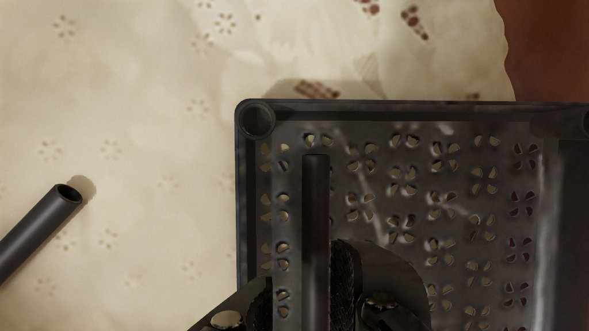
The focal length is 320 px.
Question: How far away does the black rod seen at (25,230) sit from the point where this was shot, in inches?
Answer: Around 5.7 inches

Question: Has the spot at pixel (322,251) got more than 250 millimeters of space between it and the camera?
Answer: No

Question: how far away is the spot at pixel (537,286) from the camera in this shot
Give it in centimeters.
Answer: Around 17.9 centimeters

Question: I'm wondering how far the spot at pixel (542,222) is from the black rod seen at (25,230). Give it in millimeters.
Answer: Around 258 millimeters

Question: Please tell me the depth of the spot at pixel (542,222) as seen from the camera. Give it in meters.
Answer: Around 0.176 meters

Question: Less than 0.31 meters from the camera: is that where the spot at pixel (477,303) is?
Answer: Yes

